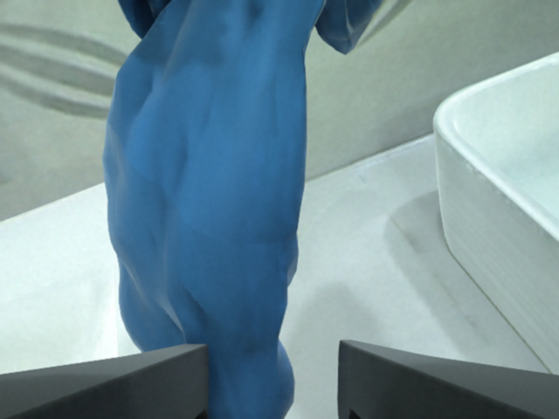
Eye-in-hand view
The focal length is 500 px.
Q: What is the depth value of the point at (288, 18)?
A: 83 millimeters
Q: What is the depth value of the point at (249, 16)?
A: 87 millimeters
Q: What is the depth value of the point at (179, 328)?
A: 89 millimeters
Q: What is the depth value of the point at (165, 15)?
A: 97 millimeters
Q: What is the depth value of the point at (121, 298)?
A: 105 millimeters
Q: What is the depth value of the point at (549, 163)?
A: 450 millimeters
